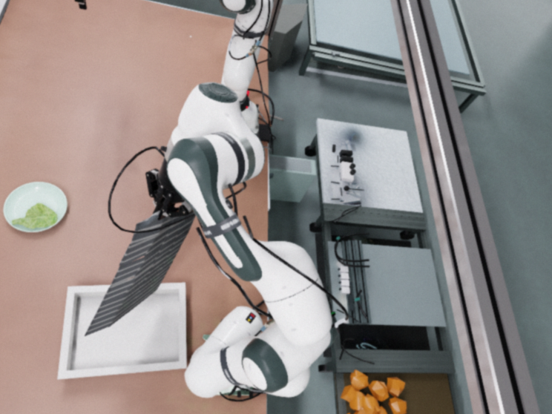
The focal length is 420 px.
nearer the camera, the pale green plate near (12, 205) or pixel (38, 31)	The pale green plate near (12, 205).
pixel (400, 328) distance to camera	2.39 metres.
camera proximity pixel (55, 104) vs pixel (198, 384)	Pixel (198, 384).
farther item, pixel (51, 374) vs the lettuce near (43, 213)	The lettuce near (43, 213).
